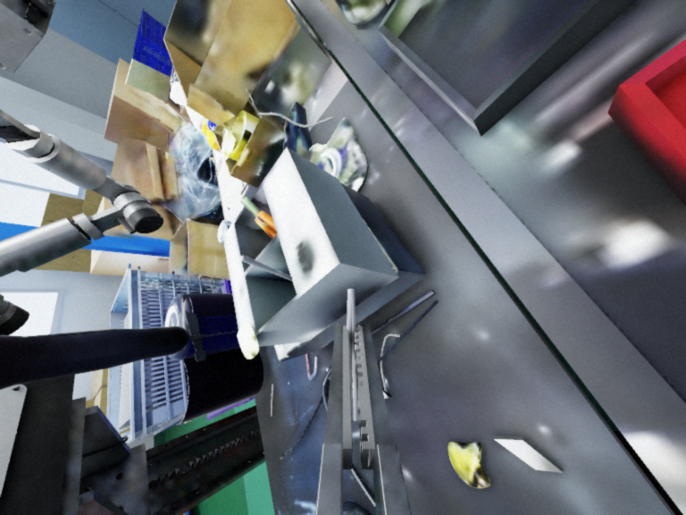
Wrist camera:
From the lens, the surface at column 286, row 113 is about 18.9 in away.
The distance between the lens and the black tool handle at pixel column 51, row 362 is 8.4 in.
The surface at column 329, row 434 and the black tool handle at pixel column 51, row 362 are 12.1 in apart.
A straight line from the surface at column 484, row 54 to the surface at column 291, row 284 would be 13.4 in long.
